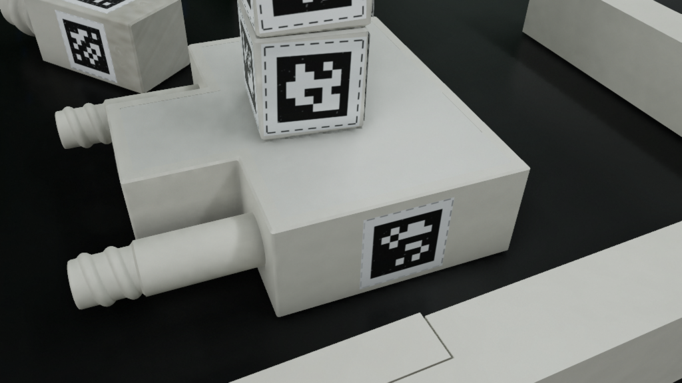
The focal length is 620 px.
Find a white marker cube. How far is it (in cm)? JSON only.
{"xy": [304, 91], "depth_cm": 16.2}
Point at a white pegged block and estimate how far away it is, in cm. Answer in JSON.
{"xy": [204, 159], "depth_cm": 16.3}
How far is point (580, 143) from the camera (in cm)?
22.8
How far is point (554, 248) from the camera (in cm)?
18.6
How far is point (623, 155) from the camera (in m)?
0.223
